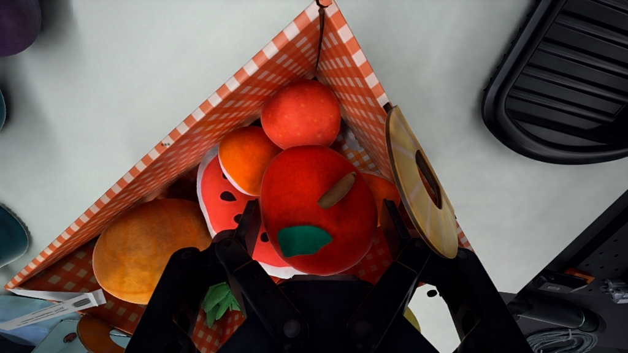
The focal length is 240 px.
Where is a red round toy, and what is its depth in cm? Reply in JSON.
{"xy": [300, 190], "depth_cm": 13.5}
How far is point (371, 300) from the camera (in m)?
0.093
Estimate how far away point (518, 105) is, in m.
0.200
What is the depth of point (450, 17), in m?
0.170
